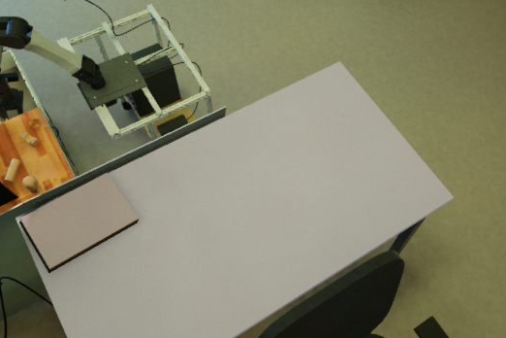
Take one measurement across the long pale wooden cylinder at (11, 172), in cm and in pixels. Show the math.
Physical size ≈ 9.2 cm
Edges: (8, 182), (16, 159)
Size in the image = √((16 - 8)² + (182 - 159)²) = 24 px
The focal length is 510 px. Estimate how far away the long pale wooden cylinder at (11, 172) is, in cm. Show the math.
Distance = focal length · physical size / size in the image = 510 · 9.2 / 24 = 195.5 cm
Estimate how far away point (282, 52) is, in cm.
294.0
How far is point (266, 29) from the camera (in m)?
3.01
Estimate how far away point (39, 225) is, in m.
1.63
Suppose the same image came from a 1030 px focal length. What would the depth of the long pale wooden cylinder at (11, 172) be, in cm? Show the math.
Distance = focal length · physical size / size in the image = 1030 · 9.2 / 24 = 394.8 cm
